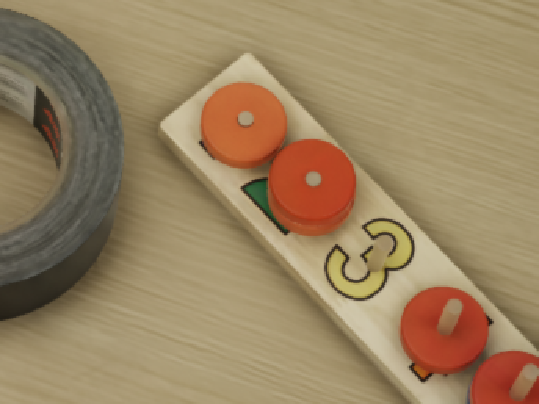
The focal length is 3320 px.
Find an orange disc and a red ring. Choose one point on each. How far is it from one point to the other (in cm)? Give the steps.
Orange disc: pixel (224, 116), depth ≈ 141.9 cm
Red ring: pixel (456, 353), depth ≈ 138.3 cm
Offset in the image plane ≈ 13.6 cm
Depth offset = 141.9 − 138.3 = 3.6 cm
Distance = √(offset in the image plane² + depth offset²) = √(13.6² + 3.6²) = 14.1 cm
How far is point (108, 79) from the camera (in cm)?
144.9
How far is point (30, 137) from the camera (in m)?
1.44
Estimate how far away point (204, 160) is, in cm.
142.2
